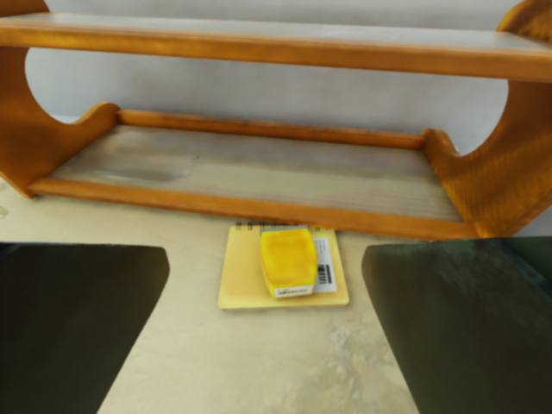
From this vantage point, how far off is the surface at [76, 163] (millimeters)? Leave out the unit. 294
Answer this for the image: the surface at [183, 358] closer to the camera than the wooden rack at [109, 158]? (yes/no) yes
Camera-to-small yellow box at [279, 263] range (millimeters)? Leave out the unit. 179
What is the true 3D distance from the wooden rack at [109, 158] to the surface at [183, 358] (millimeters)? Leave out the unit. 266
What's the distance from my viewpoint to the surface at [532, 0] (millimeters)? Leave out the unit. 188
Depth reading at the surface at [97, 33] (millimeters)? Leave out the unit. 139
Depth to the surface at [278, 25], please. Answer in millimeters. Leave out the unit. 210
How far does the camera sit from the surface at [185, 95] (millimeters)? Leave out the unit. 362
